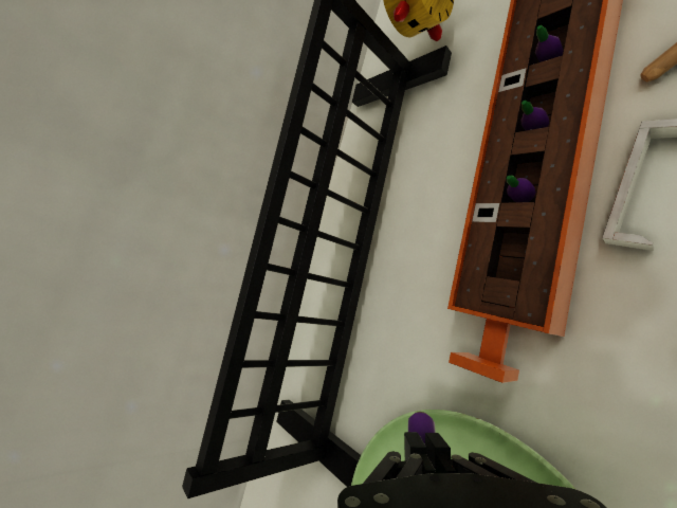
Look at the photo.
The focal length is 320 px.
Under 50 centimeters from my fingertips to the railing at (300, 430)?
yes
How much reach is still needed along the approach axis to get level with the trough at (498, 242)?
4.1 centimeters
Please say if the trough is on the left or right of the tool.
right
My hand camera: how far up or down to the trough from my aim?
up 12.1 centimeters
